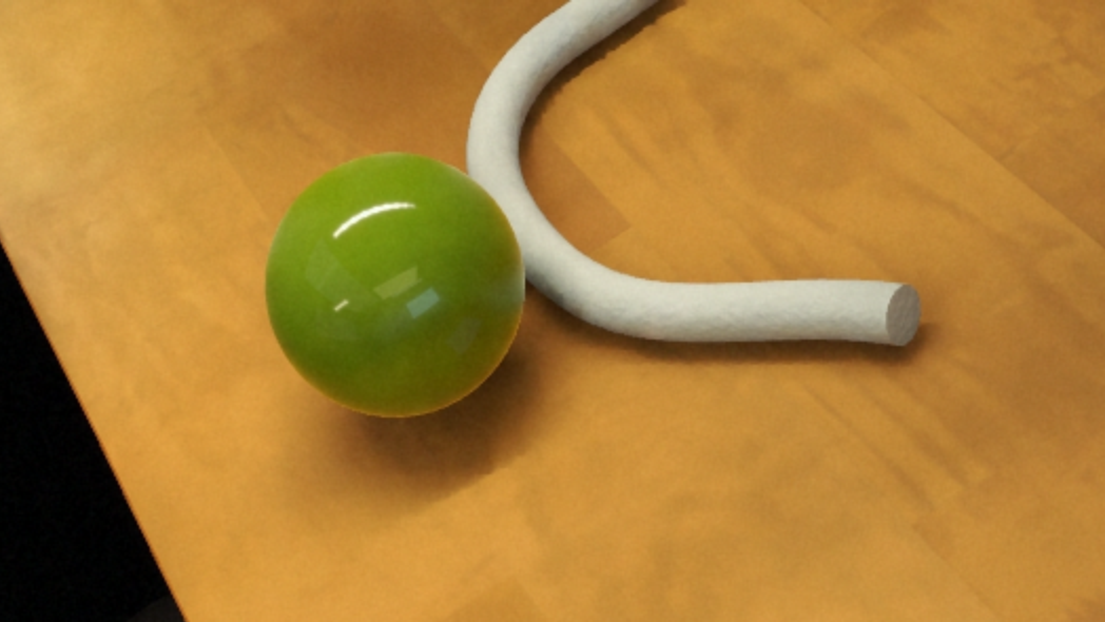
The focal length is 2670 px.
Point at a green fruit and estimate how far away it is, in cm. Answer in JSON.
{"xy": [361, 268], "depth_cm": 62.3}
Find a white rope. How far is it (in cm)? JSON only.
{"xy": [511, 93], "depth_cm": 73.0}
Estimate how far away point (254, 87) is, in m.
0.817
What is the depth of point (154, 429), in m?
0.715
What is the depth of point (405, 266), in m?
0.622
